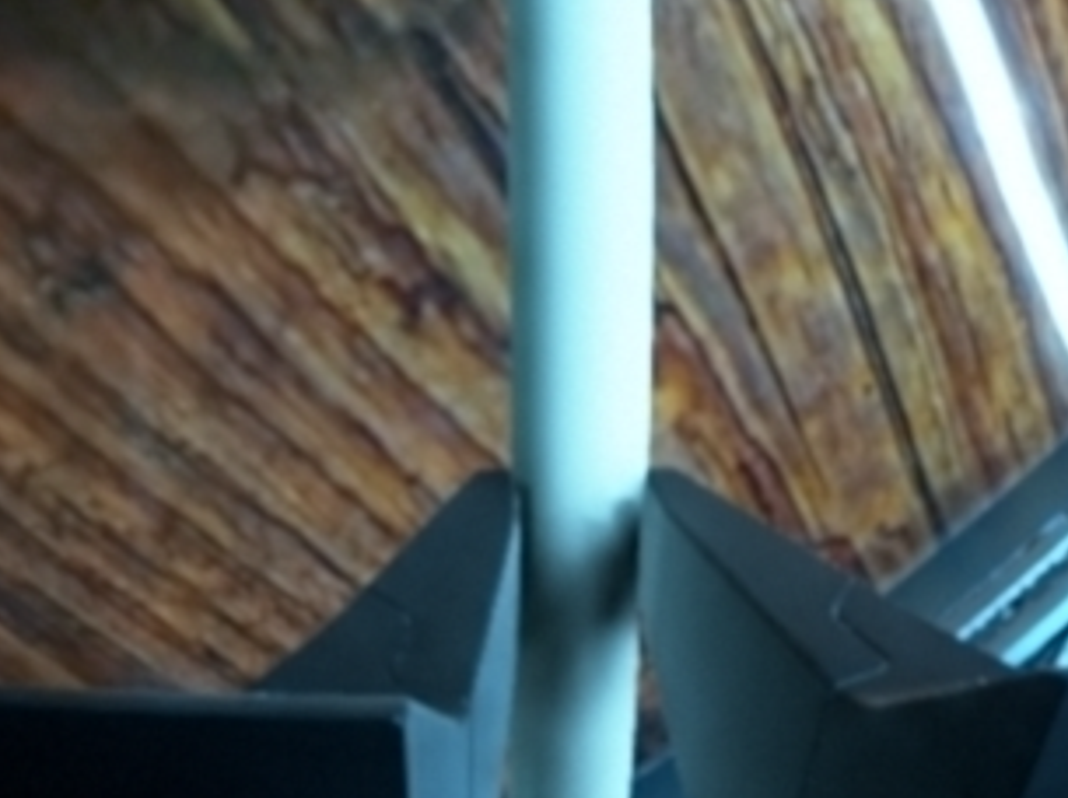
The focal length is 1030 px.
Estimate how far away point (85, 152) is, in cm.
27.1
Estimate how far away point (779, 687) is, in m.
0.071
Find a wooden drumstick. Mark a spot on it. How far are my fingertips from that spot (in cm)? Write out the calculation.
Where the fingertips would meet: at (560, 512), depth ~ 11.5 cm
Wooden drumstick: at (593, 15), depth ~ 9.5 cm
Forward = object depth - fingertip depth = 9.5 - 11.5 = -2.0 cm
Right of the fingertips ~ 0.2 cm
Down from the fingertips ~ -5.0 cm
Total distance = sqrt(forward**2 + right**2 + down**2) = sqrt((-2.0)**2 + 0.2**2 + (-5.0)**2) = 5.4 cm
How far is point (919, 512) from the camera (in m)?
0.438
